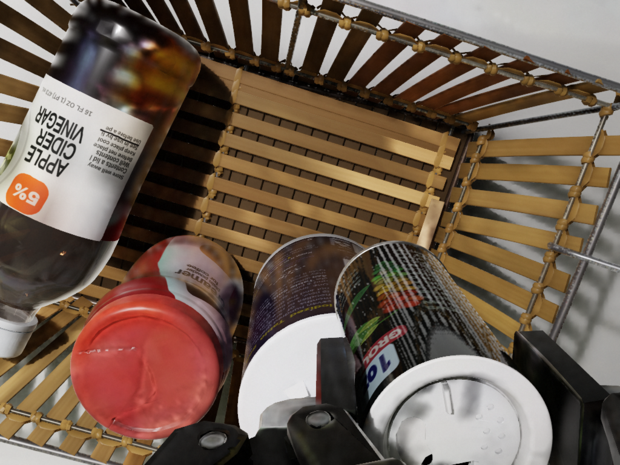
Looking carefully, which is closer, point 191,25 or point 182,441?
point 182,441

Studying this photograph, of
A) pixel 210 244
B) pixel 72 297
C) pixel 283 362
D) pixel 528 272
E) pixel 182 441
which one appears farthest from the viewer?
pixel 72 297

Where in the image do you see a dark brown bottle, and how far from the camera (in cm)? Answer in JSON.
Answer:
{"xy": [57, 217], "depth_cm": 32.7}

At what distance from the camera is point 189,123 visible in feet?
1.28

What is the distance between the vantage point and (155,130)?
34.1cm

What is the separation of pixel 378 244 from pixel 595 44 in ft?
0.82

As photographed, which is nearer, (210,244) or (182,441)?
(182,441)

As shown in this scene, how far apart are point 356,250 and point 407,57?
0.380ft

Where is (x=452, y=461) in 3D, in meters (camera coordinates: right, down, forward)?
(0.030, 0.048, 0.143)

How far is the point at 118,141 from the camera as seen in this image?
12.96 inches

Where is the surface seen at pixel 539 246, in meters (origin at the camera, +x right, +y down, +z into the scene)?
(0.117, 0.007, 0.344)

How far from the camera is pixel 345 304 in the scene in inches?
7.86

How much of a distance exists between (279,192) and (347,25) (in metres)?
0.13

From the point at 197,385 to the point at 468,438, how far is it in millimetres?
174

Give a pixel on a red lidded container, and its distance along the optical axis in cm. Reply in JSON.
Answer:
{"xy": [178, 273], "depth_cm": 32.9}

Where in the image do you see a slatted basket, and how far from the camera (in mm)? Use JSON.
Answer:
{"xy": [238, 83], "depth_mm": 385}

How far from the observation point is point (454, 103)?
36.8cm

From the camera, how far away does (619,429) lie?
111 millimetres

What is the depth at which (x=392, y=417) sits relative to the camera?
0.14m

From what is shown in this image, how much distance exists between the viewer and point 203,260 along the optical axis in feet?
1.17
